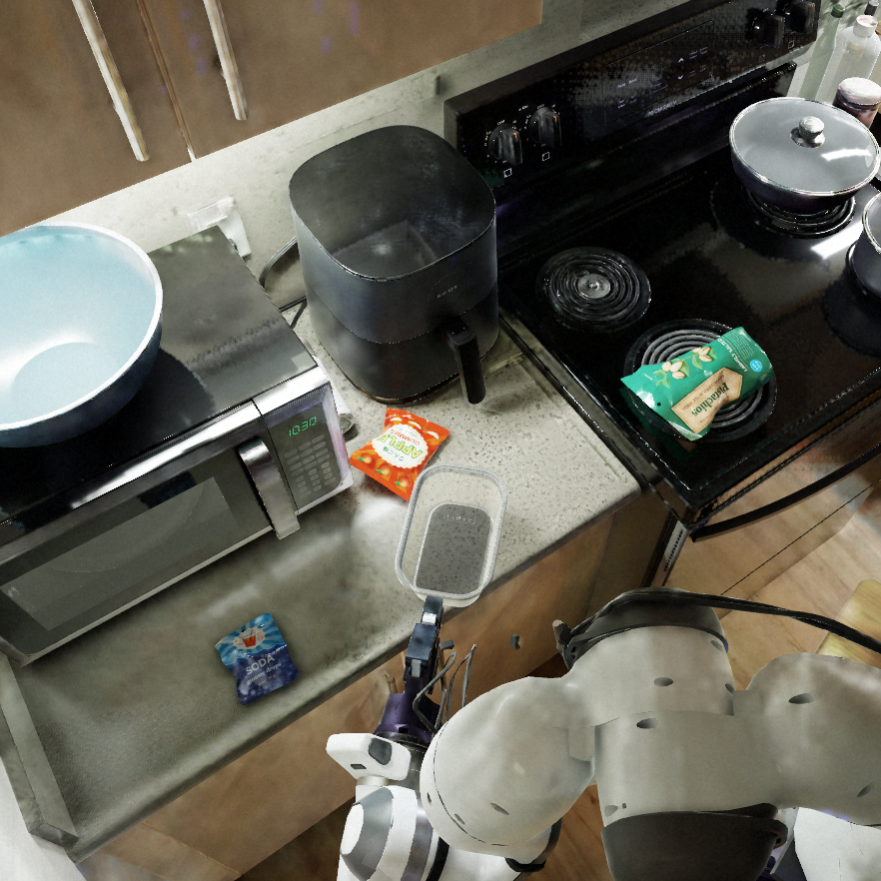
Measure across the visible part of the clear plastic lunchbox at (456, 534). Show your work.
Actual size ~ 13.0 cm
Edge pixels: (403, 524), (499, 543)
Size in the image = sqrt((499 - 403)**2 + (543 - 524)**2) = 98 px
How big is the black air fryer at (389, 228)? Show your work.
Actual size ~ 41.2 cm
Edge pixels: (389, 125), (389, 404)
Size in the image = 404 - 125 = 279 px
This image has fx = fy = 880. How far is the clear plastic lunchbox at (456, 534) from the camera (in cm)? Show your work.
Depth = focal length * actual size / size in the image = 880 * 13.0 / 98 = 116.7 cm
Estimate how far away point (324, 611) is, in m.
1.188
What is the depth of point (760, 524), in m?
1.549
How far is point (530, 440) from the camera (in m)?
1.349
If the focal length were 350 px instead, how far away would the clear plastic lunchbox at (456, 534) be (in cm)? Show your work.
Depth = focal length * actual size / size in the image = 350 * 13.0 / 98 = 46.4 cm
